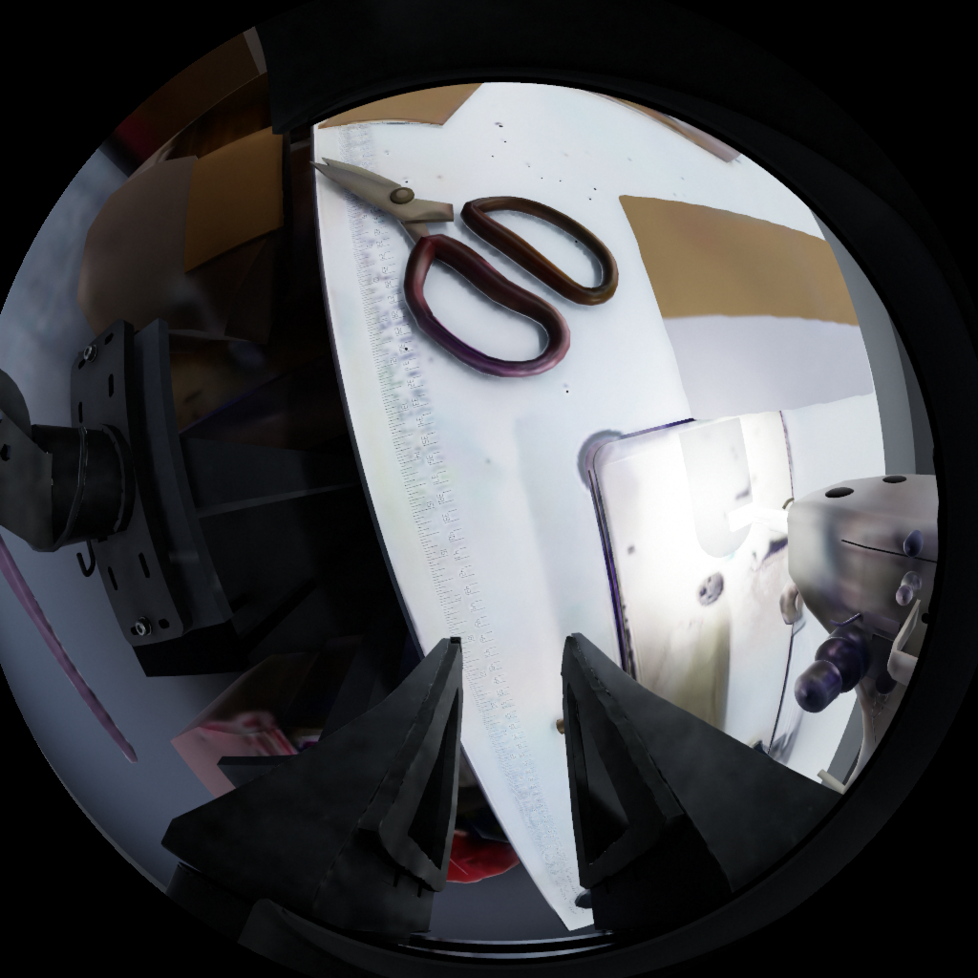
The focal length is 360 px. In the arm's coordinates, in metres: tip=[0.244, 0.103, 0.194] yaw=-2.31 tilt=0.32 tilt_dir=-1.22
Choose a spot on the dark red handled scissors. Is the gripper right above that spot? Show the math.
Dark red handled scissors: at (414, 223)
Where the gripper would land: (479, 563)
Error right in the image ≈ -0.034 m
Error up in the image ≈ 0.193 m
Image right, in the arm's axes = (cos(yaw), sin(yaw)) = (cos(-2.31), sin(-2.31)) = (-0.674, -0.739)
Image up, in the arm's axes = (-sin(yaw), cos(yaw)) = (0.739, -0.674)
Move = error right × image right + error up × image up = -0.034 × (-0.674, -0.739) + 0.193 × (0.739, -0.674) = (0.166, -0.105) m
Target = tip + move = (0.244, 0.103) + (0.166, -0.105) = (0.410, -0.002) m
Length of the move = √(0.166² + (-0.105)²) = 0.196 m
Lined up (within 0.02 m)? 0.196 ≥ 0.02, so no
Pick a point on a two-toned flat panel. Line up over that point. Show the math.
Two-toned flat panel: at (754, 338)
Where the gripper would land: (479, 563)
Error right in the image ≈ 0.208 m
Error up in the image ≈ 0.145 m
Image right, in the arm's axes = (cos(yaw), sin(yaw)) = (cos(-2.31), sin(-2.31)) = (-0.674, -0.739)
Image up, in the arm's axes = (-sin(yaw), cos(yaw)) = (0.739, -0.674)
Move = error right × image right + error up × image up = 0.208 × (-0.674, -0.739) + 0.145 × (0.739, -0.674) = (-0.033, -0.251) m
Target = tip + move = (0.244, 0.103) + (-0.033, -0.251) = (0.211, -0.148) m
Length of the move = √((-0.033)² + (-0.251)²) = 0.253 m
Already lined up (within 0.02 m)? 0.253 ≥ 0.02, so no
